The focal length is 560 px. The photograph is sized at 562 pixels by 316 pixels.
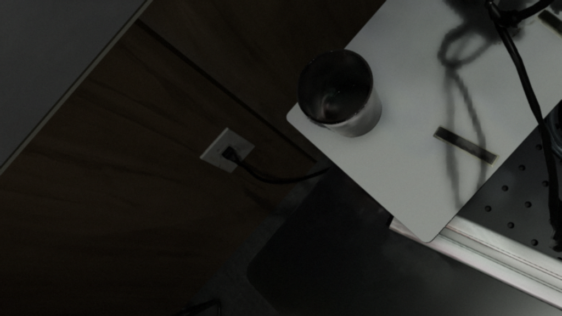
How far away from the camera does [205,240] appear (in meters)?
1.411

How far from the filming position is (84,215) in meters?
0.988

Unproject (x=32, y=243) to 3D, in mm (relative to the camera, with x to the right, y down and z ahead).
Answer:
(-417, 144, 939)

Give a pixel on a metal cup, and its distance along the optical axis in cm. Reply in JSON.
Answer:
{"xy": [345, 75], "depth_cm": 55.4}

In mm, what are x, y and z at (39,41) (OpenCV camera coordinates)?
(-294, -142, 684)

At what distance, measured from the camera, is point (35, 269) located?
994mm

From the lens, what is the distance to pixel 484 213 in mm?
543

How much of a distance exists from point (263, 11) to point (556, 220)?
0.751 m

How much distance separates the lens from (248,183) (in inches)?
53.75

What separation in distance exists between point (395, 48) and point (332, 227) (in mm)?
200

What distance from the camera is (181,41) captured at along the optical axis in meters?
0.861

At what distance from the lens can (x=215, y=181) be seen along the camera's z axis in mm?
1239

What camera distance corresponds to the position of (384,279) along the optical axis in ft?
1.878

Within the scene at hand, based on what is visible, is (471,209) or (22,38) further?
(22,38)

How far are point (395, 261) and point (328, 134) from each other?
0.147 m

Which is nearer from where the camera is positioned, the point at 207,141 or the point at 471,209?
the point at 471,209

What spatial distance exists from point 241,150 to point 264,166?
0.159m

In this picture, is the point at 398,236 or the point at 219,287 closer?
the point at 398,236
